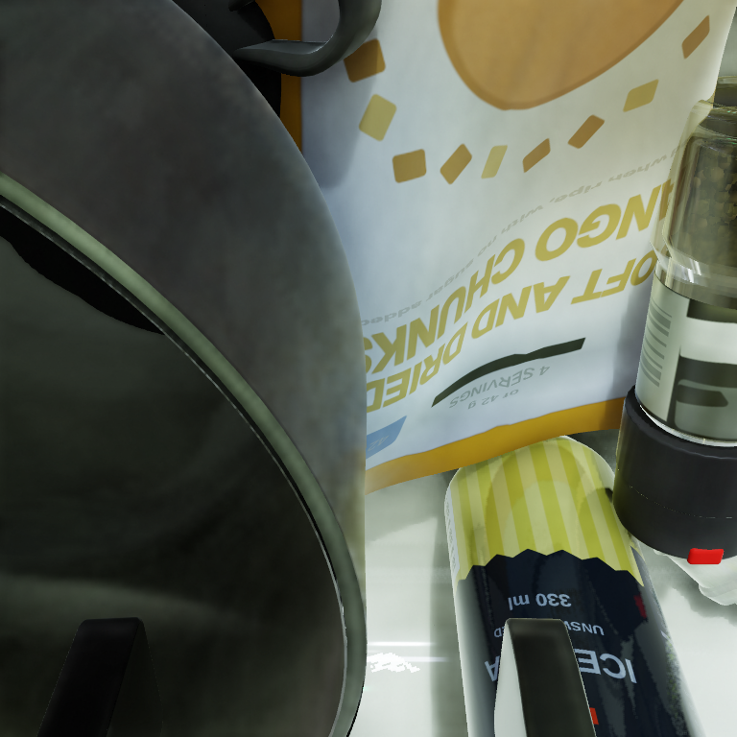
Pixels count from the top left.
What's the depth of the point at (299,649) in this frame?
About 14.5 cm

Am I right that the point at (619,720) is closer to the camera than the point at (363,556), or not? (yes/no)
No

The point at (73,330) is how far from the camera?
About 17.6 cm

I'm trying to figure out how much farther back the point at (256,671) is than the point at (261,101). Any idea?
About 3.2 cm

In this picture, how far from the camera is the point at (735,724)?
About 28.7 cm

